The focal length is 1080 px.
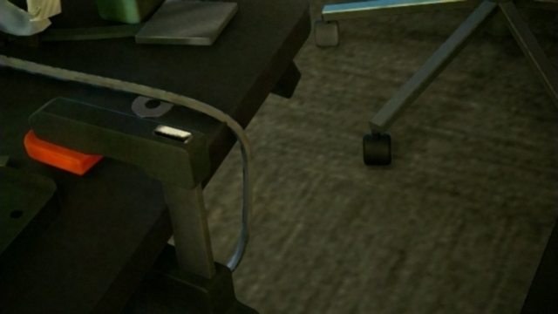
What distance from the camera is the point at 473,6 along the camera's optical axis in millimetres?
2016

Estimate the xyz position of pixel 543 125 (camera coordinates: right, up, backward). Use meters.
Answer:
(0.471, 0.057, -1.918)

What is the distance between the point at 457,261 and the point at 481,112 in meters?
0.384

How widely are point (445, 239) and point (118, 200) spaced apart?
1.275m

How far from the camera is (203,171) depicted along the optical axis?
18.41 inches

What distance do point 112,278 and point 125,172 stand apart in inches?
2.74

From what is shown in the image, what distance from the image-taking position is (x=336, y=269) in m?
1.690

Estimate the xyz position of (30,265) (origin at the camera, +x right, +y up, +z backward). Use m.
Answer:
(-0.108, -0.047, -0.467)

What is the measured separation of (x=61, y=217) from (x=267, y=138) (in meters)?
1.471

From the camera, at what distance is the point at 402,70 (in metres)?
2.083

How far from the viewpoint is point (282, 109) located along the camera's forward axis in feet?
6.628

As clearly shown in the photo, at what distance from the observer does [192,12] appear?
600 mm

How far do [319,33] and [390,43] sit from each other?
14.6 centimetres

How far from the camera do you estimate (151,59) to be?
58.2 centimetres

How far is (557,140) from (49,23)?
1516 mm

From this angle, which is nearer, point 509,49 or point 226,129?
point 226,129

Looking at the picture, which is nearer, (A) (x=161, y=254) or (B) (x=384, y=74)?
(A) (x=161, y=254)

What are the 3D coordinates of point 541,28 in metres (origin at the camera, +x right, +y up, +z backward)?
(0.525, 0.257, -2.152)

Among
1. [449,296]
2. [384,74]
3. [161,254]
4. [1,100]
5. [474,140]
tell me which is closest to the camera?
[161,254]

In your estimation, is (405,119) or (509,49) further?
(509,49)

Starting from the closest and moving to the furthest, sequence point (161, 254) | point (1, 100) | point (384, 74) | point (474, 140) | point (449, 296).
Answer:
point (161, 254)
point (1, 100)
point (449, 296)
point (474, 140)
point (384, 74)

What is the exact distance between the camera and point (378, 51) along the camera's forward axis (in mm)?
2138

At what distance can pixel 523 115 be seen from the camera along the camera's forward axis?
6.377 feet
